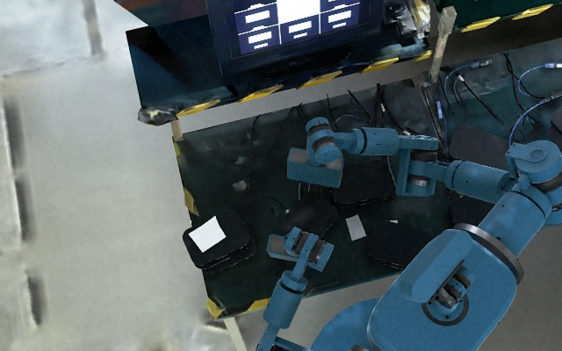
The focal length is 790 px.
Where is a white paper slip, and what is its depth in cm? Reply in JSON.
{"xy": [214, 232], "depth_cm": 209.0}
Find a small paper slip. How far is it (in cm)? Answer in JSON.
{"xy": [357, 228], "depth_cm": 217.3}
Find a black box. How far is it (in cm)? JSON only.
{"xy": [356, 188], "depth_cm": 215.9}
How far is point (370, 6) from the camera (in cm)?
210.3
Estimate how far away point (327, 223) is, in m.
2.117
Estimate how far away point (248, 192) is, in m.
2.225
